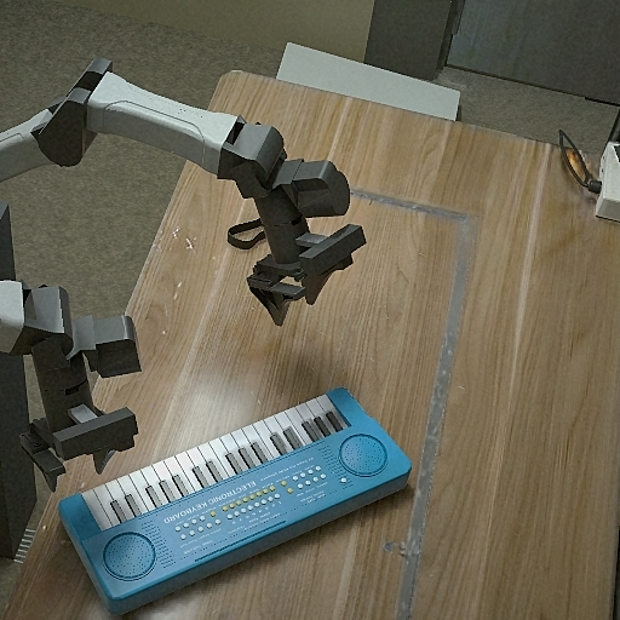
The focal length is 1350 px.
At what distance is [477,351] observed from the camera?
1962 mm

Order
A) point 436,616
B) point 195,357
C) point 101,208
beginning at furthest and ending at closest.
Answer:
1. point 101,208
2. point 195,357
3. point 436,616

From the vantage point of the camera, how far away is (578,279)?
2074 mm

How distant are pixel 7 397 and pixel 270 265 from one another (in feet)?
2.44

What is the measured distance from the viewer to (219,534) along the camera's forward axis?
5.498ft

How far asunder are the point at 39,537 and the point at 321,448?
0.38m

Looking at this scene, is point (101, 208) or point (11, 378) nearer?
point (11, 378)

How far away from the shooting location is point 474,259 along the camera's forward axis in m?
2.08

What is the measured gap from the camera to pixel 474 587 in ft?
5.63

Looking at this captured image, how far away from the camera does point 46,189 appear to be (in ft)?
10.71

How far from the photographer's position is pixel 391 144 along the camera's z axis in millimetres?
2221

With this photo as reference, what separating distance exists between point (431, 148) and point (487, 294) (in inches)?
12.48

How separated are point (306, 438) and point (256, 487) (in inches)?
4.35

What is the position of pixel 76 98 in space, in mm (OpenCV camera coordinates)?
(-289, -262, 1669)

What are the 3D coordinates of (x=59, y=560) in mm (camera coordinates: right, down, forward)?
(-312, 312, 1680)

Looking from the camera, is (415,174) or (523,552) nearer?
(523,552)

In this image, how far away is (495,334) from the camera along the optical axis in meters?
1.99

